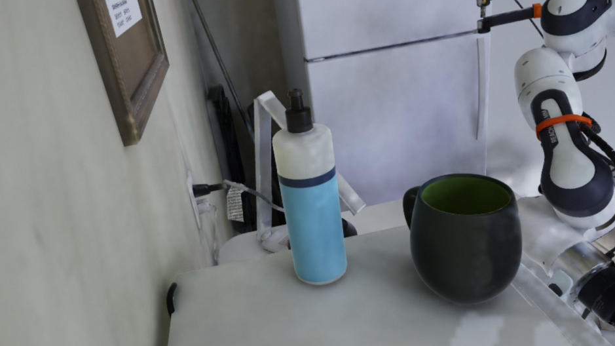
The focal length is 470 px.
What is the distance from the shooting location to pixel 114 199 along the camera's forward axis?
438 mm

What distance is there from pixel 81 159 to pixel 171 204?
1.186 feet

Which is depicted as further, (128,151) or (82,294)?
(128,151)

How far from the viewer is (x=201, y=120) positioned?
1.66m

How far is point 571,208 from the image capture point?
28.57 inches

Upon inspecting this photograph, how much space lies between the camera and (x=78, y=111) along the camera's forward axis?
0.39 meters

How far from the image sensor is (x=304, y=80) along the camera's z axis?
1830mm

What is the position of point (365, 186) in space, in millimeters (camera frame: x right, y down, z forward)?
(241, 56, 1935)

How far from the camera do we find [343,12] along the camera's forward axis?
1.63 metres

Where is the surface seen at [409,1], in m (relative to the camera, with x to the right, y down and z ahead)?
(0.361, -0.609, 1.663)

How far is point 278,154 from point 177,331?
21.4 cm

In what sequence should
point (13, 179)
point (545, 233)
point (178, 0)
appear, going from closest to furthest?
point (13, 179)
point (545, 233)
point (178, 0)

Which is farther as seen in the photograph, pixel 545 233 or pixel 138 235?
pixel 545 233

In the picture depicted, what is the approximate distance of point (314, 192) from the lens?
1.533 ft

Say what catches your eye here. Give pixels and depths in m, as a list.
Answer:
- dark mug (479,242): 0.409 m
- desk lamp (262,121): 1.027 m

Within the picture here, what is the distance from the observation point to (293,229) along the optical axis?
495 mm

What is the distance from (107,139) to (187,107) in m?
0.85

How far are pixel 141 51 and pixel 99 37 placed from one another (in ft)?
0.88
